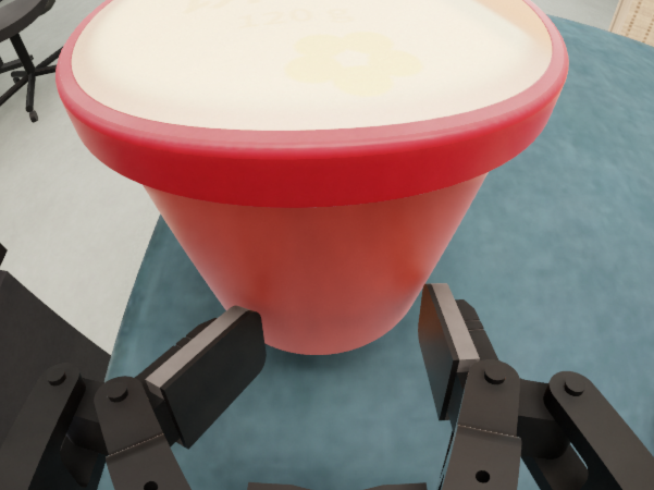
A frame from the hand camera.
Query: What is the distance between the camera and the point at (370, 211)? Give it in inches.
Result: 2.8 in
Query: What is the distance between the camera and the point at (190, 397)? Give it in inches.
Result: 3.5 in
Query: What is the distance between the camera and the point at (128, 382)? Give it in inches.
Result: 3.2 in
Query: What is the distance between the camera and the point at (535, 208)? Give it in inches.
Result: 8.9 in
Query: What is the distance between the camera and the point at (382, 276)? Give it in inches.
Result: 3.8 in
